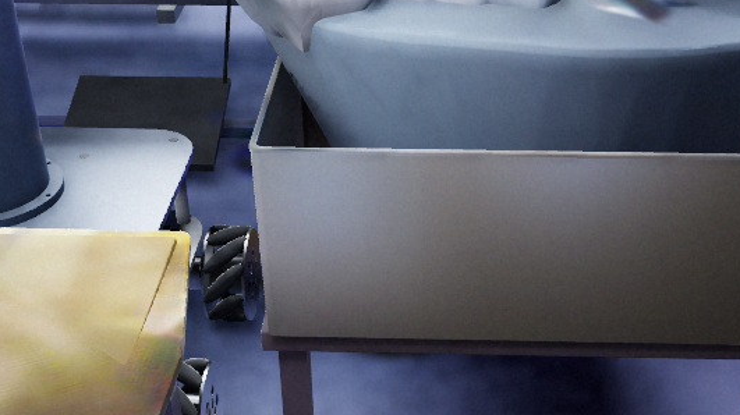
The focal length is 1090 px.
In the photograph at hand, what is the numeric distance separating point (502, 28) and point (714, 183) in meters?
0.239

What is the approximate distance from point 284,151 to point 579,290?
1.043 feet

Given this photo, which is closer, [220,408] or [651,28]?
[651,28]

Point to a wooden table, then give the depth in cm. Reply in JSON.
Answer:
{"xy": [113, 309], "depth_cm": 88.9}

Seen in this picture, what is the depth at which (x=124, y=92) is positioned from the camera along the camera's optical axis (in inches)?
82.39

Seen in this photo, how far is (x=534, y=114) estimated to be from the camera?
1.026 m

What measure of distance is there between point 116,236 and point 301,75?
0.270 m

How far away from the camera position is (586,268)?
104.6 cm

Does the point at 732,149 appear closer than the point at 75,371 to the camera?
No

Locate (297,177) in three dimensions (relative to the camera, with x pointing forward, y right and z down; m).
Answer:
(1.010, -0.067, -0.027)

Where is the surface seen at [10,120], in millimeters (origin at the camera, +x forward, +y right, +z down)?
(1324, -430, -103)

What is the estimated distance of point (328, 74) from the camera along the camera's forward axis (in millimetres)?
1079

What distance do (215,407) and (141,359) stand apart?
529 millimetres

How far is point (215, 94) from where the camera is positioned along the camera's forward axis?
2.084 metres

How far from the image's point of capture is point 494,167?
99.5 cm

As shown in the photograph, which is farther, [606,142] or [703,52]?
[606,142]

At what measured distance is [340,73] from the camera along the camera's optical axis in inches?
41.95

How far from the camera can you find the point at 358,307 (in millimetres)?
1084
